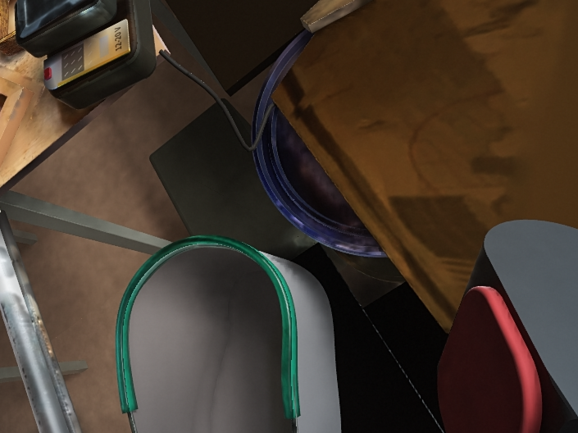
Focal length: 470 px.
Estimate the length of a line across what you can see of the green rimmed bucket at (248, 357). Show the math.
Real size ~ 28.4 cm
Edges: (115, 353), (335, 353)
Size in the image = 335 - 115 = 220 px
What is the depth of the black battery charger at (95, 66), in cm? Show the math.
Real size ~ 12.7 cm
Edges: (55, 98), (152, 23)
Size in the image = sqrt((152 - 55)**2 + (98 - 23)**2) = 123 px
Distance from the camera = focal length * real size / size in the image = 470 * 12.7 / 123 = 48.5 cm
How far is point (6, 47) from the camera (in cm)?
57.1
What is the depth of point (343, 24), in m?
0.537
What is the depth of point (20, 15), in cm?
48.8
